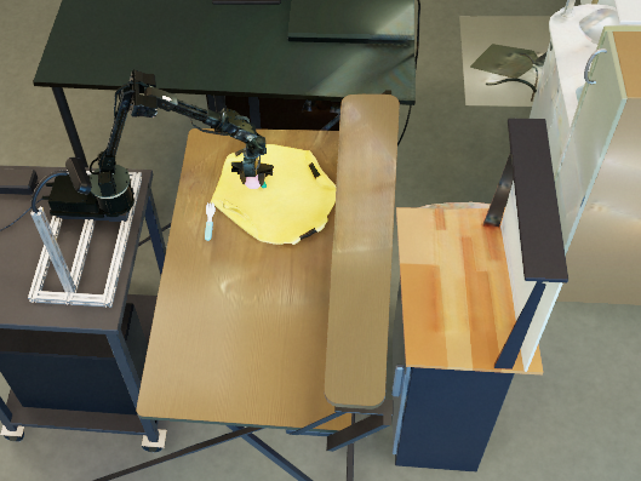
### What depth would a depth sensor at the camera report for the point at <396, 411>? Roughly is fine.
~2.3 metres

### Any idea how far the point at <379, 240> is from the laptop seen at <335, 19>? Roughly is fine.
~1.0 metres

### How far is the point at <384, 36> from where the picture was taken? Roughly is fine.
~2.5 metres

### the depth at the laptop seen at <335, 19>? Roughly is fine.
~2.6 metres

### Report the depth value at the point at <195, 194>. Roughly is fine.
~2.1 metres

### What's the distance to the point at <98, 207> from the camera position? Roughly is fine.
~2.0 metres

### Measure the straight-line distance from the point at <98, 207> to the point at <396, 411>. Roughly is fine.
~0.9 metres

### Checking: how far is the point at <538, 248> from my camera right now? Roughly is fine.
~1.7 metres

